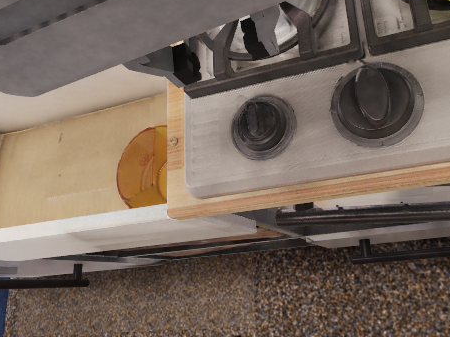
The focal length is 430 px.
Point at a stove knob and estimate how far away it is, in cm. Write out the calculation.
Pixel: (255, 124)
Endpoints: (261, 101), (261, 152)
Size in pixels = 152 − 101 = 51 px
Real size ≈ 3.6 cm
Distance = focal length × real size ÷ size in pixels = 430 × 3.6 ÷ 51 = 30.4 cm
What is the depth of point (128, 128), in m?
0.486
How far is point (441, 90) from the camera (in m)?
0.268
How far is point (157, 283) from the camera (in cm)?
90.5
